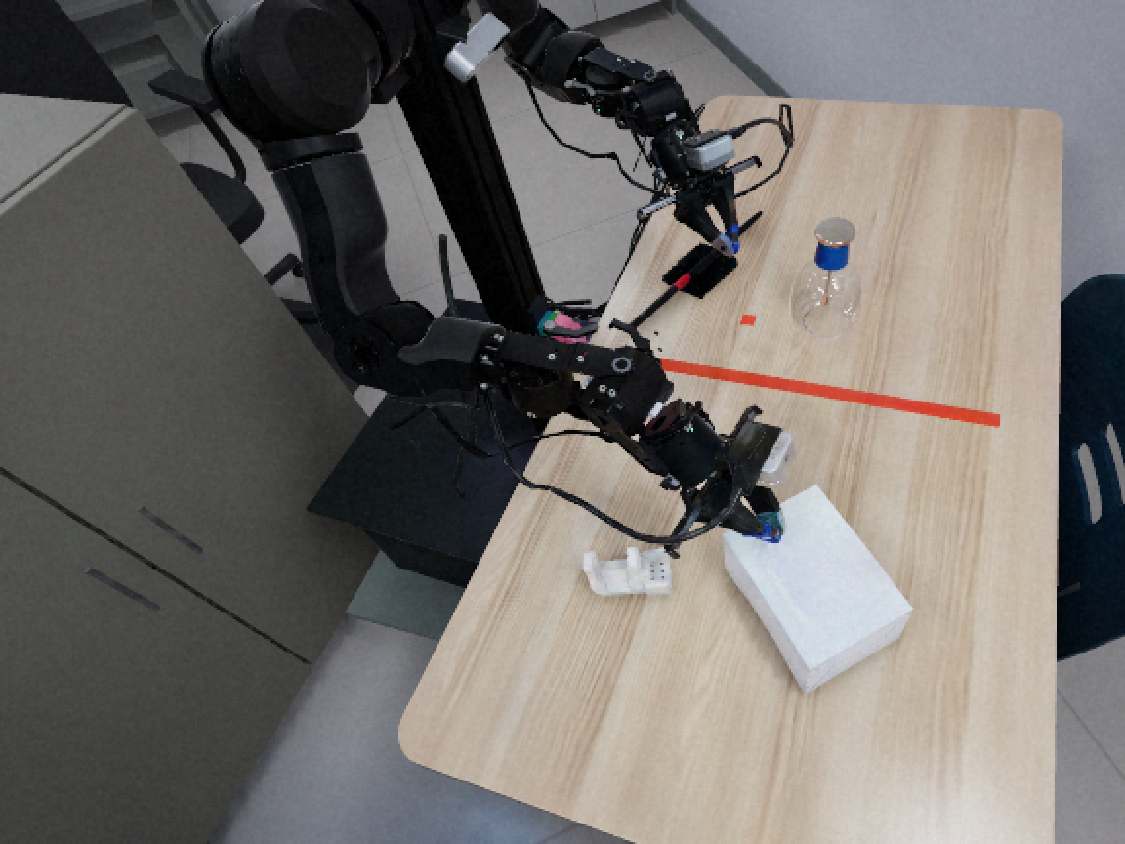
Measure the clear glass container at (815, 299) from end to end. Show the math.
Actual size: about 9.2 cm
Endpoints: (789, 298), (863, 302)
Size in pixels = sqrt((863 - 789)^2 + (302 - 298)^2) = 74 px
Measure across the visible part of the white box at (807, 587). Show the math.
Actual size: about 12.9 cm
Endpoints: (760, 617), (869, 550)
Size in pixels = sqrt((869 - 760)^2 + (617 - 550)^2) = 128 px
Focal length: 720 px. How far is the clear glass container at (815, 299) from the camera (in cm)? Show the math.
Depth = focal length * actual size / size in pixels = 720 * 9.2 / 74 = 89.5 cm
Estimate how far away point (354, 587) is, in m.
1.564
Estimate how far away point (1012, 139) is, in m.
1.159
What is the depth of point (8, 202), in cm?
85.1
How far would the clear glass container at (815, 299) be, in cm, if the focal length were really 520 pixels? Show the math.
Depth = focal length * actual size / size in pixels = 520 * 9.2 / 74 = 64.6 cm
